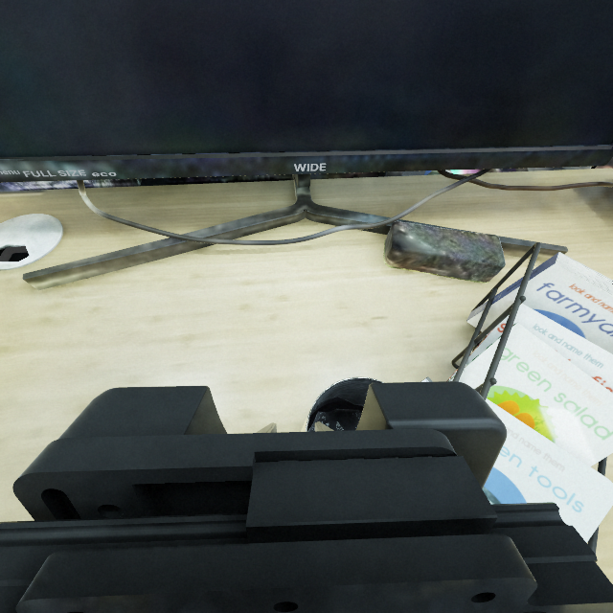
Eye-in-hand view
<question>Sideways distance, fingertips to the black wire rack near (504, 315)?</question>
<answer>Right by 14.3 cm.</answer>
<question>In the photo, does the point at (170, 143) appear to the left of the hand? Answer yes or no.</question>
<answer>Yes.</answer>
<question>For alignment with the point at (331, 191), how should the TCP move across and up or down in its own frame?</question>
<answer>Right by 5.4 cm, up by 10.2 cm.</answer>
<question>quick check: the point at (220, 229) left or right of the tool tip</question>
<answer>Left.</answer>
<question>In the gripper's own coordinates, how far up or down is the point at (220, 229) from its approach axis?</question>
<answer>Up by 6.5 cm.</answer>
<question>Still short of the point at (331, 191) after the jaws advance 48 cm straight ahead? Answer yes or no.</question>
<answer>No.</answer>
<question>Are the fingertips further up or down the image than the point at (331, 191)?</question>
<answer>Down.</answer>
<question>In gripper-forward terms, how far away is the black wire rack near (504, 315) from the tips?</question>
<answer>5.5 cm.</answer>
